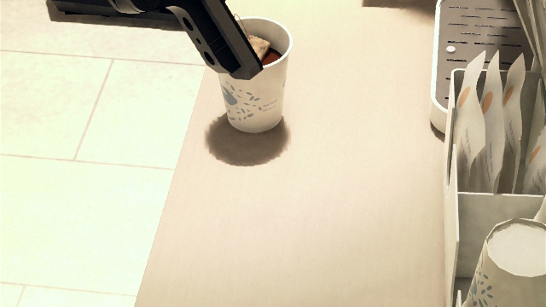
**Question:** Order the white packets at (473, 129) and the water dispenser drip tray at (438, 111) by distance to the camera: which is closest? Answer in a sentence.
**Answer:** Looking at the white packets at (473, 129) and the water dispenser drip tray at (438, 111), the camera sits closer to the white packets.

**Question:** Which is closer to where the photo was taken from, the spot at pixel (541, 269) or the spot at pixel (352, 254)? Answer in a sentence.
**Answer:** In the depth comparison of the spot at pixel (541, 269) and the spot at pixel (352, 254), the closer one is the spot at pixel (541, 269).

**Question:** Depth to the spot at pixel (490, 155), please. Answer in a sentence.
**Answer:** The distance from the camera to the spot at pixel (490, 155) comes out to 884 mm.

